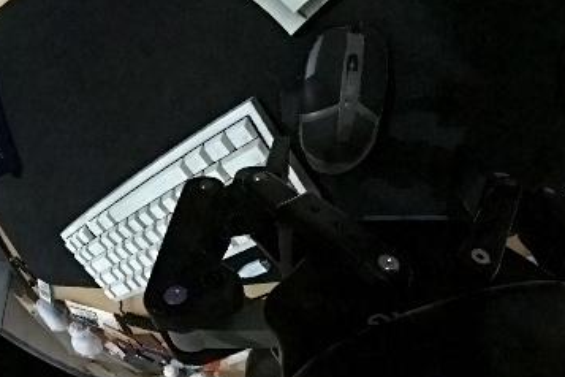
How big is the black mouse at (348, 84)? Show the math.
True size ≈ 10.7 cm
Edges: (303, 151), (382, 36)
Size in the image = √((382 - 303)² + (151 - 36)²) = 140 px
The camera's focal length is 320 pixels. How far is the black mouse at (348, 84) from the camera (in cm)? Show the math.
Distance from the camera = focal length × true size / size in the image = 320 × 10.7 / 140 = 24.5 cm
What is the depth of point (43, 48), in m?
0.219
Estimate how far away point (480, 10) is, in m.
0.238
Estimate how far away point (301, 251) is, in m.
0.098
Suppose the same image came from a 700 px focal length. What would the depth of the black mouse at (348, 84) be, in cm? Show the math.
Distance from the camera = focal length × true size / size in the image = 700 × 10.7 / 140 = 53.5 cm
